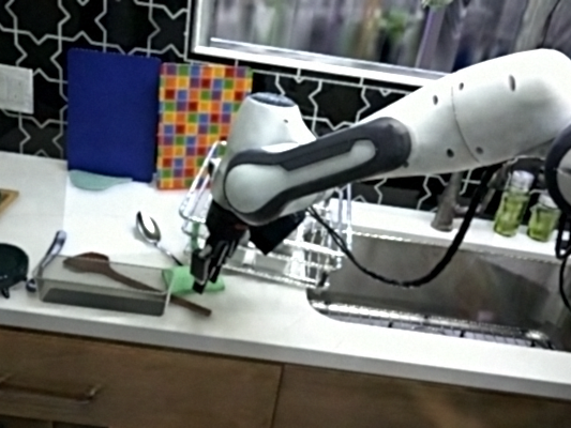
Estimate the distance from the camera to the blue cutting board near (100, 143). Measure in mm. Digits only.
1425
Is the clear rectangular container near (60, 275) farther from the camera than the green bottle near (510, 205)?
No
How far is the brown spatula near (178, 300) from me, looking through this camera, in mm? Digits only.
1021
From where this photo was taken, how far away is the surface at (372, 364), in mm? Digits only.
990
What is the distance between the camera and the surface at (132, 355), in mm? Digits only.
989
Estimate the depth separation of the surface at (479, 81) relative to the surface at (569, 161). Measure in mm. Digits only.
91
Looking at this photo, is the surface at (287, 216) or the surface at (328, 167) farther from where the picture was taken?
surface at (287, 216)
